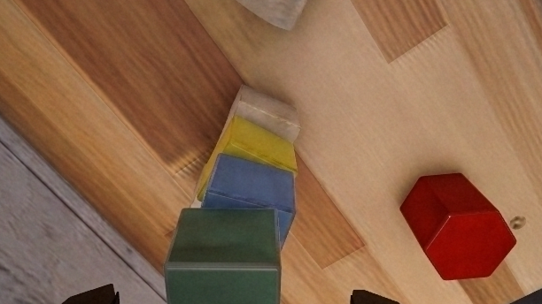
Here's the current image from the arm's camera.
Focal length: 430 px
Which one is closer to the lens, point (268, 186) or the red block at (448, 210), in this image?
point (268, 186)
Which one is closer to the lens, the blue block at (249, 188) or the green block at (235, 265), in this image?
the green block
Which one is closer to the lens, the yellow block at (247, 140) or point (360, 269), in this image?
the yellow block at (247, 140)
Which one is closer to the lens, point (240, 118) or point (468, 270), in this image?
point (240, 118)
